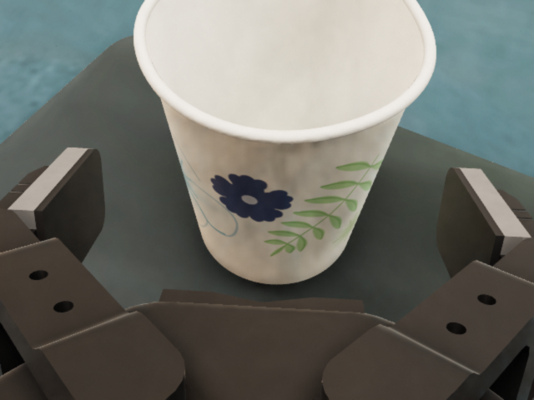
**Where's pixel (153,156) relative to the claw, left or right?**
My answer: left.

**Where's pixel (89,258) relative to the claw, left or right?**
My answer: left.

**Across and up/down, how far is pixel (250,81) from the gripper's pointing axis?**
The gripper should go 0.9 cm left and 1.4 cm up.

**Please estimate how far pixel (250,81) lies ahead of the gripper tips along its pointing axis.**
5.2 cm ahead.

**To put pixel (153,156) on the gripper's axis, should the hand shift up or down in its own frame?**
In gripper coordinates, pointing straight at pixel (153,156) requires the gripper to move down.

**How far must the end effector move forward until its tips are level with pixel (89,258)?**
2.7 cm forward.

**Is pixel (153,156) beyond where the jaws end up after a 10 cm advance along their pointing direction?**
No.

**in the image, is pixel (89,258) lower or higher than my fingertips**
In the image, pixel (89,258) appears lower than the fingertips.

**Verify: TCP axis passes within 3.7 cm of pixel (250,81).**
Yes.

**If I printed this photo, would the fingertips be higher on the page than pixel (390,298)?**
Yes.

